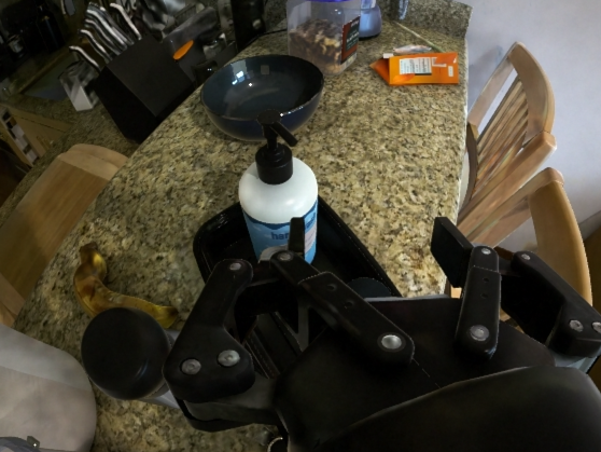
### Which is more close to camera, the surface at (519, 38) or the black knife block at (134, 101)?
(1) the black knife block at (134, 101)
(2) the surface at (519, 38)
1

### What's the distance between the dark blue bowl at (227, 94) and the black knife block at (134, 101)?
(1) 8 in
(2) 14 in
1

### which is nearer, the clear jar at (313, 38) or the surface at (436, 430)
(1) the clear jar at (313, 38)
(2) the surface at (436, 430)
2

### what depth is the surface at (166, 265) at
(1) 14 in
(2) 6 in
(3) 9 in
1

### Find the distance between the dark blue bowl at (227, 94) and the camera.
(1) 10 in
(2) 5 in
(3) 36 in
(4) 19 in
4

